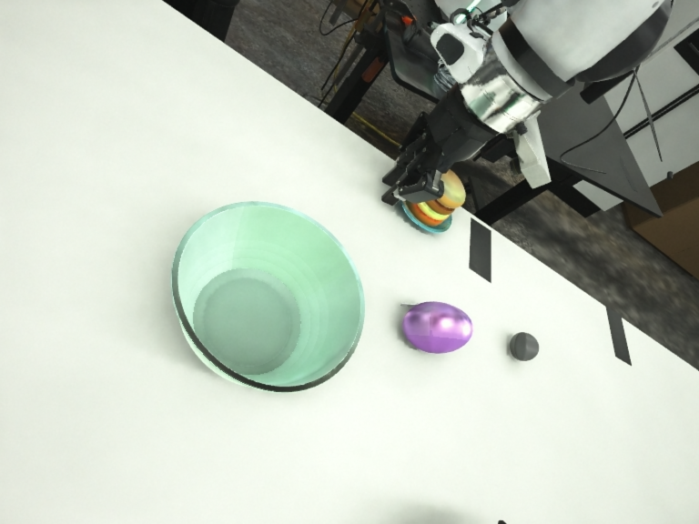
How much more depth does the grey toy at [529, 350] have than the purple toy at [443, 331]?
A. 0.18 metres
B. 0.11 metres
B
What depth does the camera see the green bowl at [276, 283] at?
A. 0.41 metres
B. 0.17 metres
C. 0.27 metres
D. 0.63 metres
A
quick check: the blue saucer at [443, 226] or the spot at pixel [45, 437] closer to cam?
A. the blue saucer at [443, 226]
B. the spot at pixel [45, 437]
B
